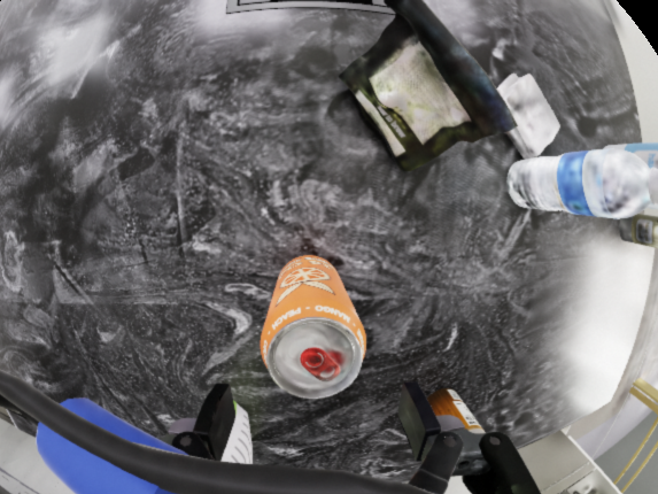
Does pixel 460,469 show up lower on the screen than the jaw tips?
yes

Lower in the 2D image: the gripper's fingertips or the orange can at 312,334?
the gripper's fingertips

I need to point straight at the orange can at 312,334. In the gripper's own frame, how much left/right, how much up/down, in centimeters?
left 0.2 centimeters and up 2.7 centimeters

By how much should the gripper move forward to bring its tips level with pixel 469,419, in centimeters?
about 9.8 centimeters

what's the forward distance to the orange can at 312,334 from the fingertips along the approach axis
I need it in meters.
about 0.014 meters

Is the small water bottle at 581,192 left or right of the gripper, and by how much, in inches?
right 9.5 inches

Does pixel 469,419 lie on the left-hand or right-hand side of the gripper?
right

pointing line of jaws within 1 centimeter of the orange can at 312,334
no

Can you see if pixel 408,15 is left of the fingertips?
no

